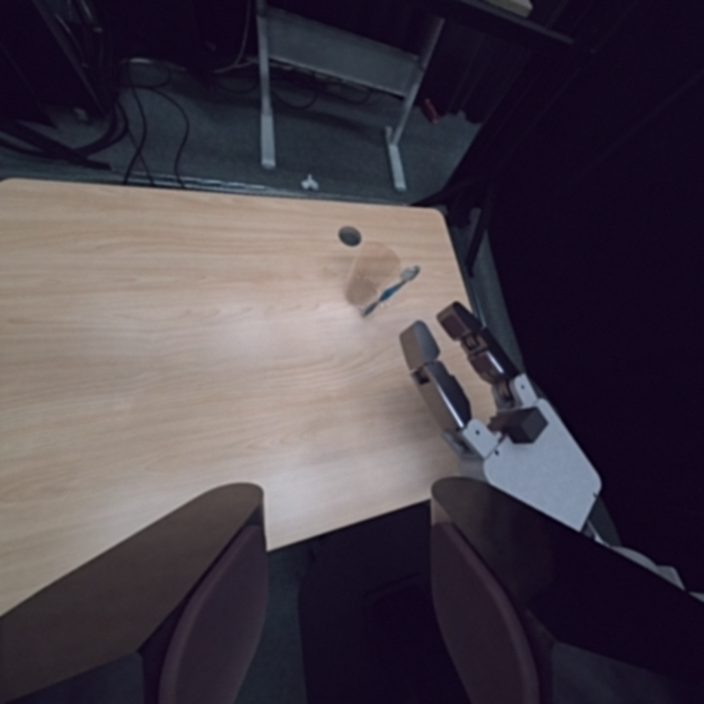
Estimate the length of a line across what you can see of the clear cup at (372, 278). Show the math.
Real size ≈ 12.6 cm
Opposite edges: (360, 314), (384, 244)
Size in pixels = sqrt((384 - 360)^2 + (314 - 244)^2) = 74 px
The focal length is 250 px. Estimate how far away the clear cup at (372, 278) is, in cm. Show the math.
Distance = focal length * real size / size in pixels = 250 * 12.6 / 74 = 42.6 cm
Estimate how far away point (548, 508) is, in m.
0.27
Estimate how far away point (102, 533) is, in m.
0.30
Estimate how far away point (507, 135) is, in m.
1.10
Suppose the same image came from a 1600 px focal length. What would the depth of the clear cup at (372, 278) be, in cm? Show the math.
Distance = focal length * real size / size in pixels = 1600 * 12.6 / 74 = 272.4 cm
